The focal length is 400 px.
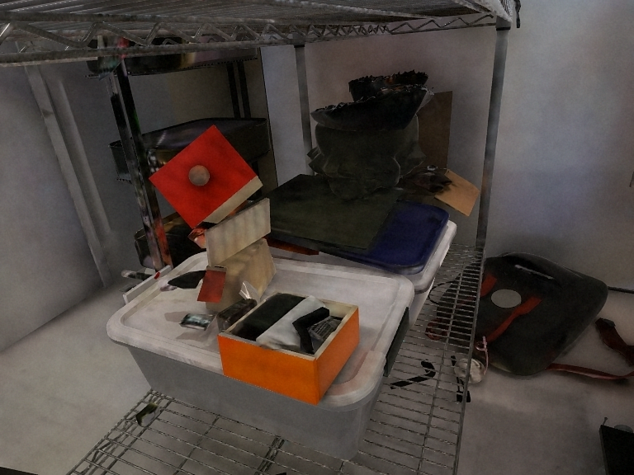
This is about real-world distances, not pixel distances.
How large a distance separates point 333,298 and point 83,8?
512 mm

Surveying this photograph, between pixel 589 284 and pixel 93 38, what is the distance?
113.0cm

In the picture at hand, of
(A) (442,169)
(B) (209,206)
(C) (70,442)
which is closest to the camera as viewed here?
(B) (209,206)

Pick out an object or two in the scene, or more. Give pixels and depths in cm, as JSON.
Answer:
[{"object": "dark flat slab", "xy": [314, 224], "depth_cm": 79.8}, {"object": "rucksack", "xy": [532, 290], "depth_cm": 96.5}, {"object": "open orange box", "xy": [319, 367], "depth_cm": 44.8}]

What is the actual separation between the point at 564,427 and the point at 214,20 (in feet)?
2.863

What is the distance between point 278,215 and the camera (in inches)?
32.56

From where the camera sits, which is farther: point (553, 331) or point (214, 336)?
point (553, 331)

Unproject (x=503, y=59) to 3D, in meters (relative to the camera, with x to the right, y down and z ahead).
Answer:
(0.420, -0.400, 0.902)

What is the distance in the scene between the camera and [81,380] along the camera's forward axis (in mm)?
963

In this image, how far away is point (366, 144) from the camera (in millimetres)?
807

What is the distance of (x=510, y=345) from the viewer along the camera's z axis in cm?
86.4

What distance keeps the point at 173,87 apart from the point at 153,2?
4.245 ft

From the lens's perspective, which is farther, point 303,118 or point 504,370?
point 303,118

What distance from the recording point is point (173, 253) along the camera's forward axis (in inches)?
44.37

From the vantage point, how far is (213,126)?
0.544 metres

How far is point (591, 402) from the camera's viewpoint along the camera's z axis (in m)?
0.791

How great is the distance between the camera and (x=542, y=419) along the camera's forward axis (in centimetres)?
76.6

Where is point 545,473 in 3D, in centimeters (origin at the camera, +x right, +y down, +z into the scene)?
(38.3, 39.7, 67.3)
